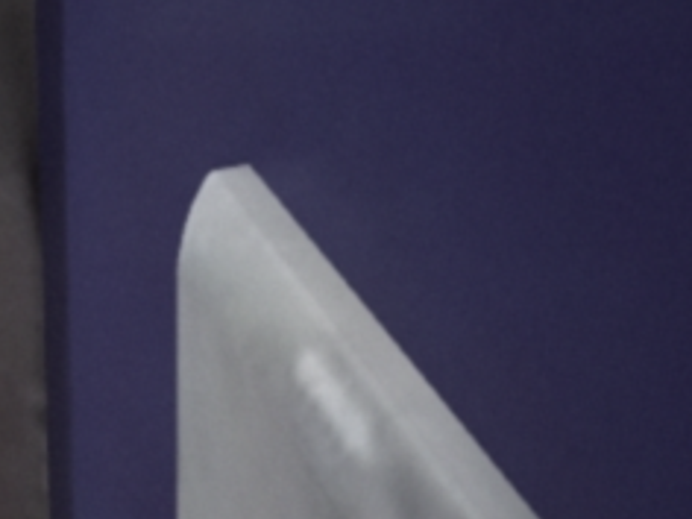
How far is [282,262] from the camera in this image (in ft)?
0.507

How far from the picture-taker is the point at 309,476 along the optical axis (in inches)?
5.54

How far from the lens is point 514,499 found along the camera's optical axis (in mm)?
127

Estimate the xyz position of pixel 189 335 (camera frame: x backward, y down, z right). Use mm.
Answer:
(-165, 6, -12)

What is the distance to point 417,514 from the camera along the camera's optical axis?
12.9 centimetres

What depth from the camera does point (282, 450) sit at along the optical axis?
0.478ft

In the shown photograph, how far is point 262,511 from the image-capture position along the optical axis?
152 millimetres

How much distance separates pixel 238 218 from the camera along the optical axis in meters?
0.162

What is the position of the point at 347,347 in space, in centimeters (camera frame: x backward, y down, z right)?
(-14.3, 0.6, 0.0)

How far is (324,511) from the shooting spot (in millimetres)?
139

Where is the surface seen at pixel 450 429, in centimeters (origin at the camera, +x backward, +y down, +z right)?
(-13.4, 1.0, 0.6)

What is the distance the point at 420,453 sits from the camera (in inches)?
5.18
